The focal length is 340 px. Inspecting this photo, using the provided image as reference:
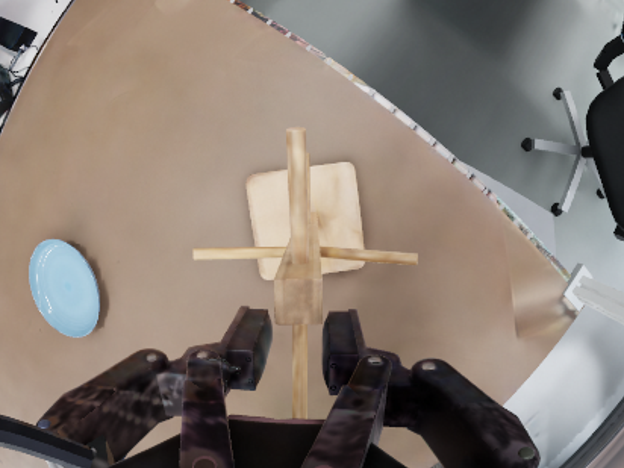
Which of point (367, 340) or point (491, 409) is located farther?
point (367, 340)

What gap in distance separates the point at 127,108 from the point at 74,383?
1.998 feet

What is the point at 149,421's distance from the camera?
0.10 metres

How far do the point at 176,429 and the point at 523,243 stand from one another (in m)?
0.76

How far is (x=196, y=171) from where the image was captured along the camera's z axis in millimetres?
500

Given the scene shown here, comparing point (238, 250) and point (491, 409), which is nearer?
point (491, 409)

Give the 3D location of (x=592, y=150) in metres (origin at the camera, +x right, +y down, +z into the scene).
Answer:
(0.877, -0.244, 0.775)

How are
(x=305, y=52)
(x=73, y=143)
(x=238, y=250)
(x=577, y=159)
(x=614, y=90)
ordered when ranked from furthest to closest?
(x=577, y=159) > (x=614, y=90) > (x=73, y=143) > (x=305, y=52) > (x=238, y=250)

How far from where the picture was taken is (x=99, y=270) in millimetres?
535

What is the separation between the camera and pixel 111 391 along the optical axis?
0.277ft

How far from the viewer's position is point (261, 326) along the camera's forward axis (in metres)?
0.15

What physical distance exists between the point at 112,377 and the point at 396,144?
18.58 inches

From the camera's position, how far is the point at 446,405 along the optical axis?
0.289 feet

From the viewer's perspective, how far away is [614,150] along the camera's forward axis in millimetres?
727

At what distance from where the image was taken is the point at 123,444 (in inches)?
3.32

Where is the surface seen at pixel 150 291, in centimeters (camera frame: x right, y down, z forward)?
(-27.9, 10.2, 53.6)

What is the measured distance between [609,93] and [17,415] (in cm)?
206.7

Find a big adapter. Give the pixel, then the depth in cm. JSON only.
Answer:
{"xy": [9, 38], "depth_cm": 42.9}

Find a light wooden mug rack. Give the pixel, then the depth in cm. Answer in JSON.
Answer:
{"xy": [303, 217], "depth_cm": 18.1}
